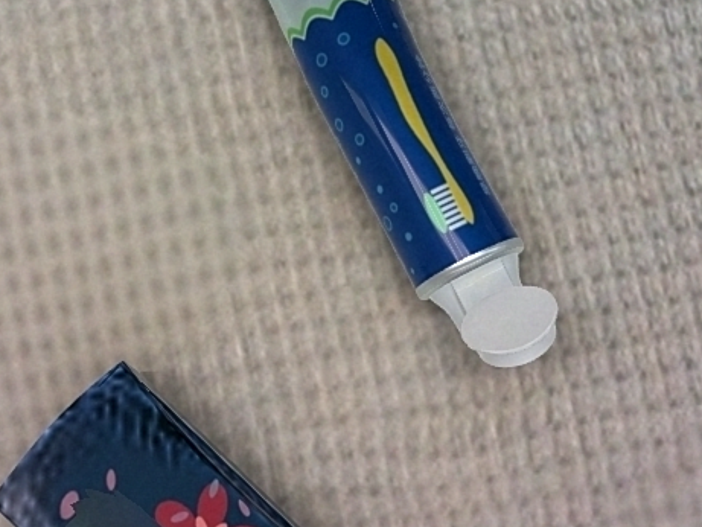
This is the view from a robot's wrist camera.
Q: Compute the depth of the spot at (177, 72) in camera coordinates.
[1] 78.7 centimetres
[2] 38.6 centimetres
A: 2
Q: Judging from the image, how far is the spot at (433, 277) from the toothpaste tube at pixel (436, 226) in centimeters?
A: 1.7 centimetres
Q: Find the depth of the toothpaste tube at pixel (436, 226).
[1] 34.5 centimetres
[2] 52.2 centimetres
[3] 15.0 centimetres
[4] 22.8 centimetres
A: 1
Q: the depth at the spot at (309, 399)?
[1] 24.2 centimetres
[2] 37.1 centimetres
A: 2
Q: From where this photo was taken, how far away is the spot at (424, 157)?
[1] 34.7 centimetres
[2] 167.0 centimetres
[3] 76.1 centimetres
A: 1
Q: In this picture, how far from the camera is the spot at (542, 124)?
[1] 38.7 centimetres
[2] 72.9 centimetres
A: 1
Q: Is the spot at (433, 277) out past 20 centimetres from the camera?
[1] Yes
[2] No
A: 1
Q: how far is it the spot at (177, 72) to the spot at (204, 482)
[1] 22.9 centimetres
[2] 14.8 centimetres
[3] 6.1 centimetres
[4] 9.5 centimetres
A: 2
